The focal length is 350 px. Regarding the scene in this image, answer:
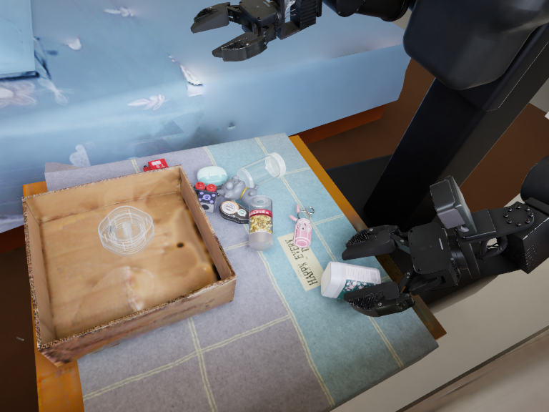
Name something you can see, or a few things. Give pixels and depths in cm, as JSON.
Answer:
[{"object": "brown cardboard box", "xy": [179, 260], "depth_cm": 57.3}, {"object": "gray toy figurine", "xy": [231, 192], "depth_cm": 65.9}, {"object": "clear capsule jar", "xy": [264, 209], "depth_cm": 61.8}, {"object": "clear plastic container", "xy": [127, 236], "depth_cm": 54.3}, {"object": "pink small bottle keychain", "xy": [304, 231], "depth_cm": 63.0}]

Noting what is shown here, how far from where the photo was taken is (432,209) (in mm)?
1026

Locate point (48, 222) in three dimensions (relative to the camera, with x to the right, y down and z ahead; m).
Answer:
(-0.374, 0.028, 0.579)

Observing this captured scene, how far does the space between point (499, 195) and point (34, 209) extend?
1.904m

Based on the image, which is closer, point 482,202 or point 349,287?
point 349,287

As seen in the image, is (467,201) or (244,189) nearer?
(244,189)

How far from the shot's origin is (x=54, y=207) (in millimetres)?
568

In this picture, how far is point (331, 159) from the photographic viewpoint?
170.4 cm

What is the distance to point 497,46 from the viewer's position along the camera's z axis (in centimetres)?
55.3

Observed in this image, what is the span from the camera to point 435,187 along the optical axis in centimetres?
42.0

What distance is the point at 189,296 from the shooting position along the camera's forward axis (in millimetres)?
473

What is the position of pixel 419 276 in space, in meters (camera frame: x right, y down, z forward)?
(0.198, 0.096, 0.480)

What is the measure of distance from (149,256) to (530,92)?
0.832 metres

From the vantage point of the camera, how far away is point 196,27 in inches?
27.15

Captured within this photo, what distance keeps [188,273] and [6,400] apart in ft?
2.393

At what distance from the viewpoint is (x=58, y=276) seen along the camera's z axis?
523mm

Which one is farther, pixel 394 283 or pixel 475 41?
pixel 475 41

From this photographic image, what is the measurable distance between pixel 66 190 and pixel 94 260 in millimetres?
121
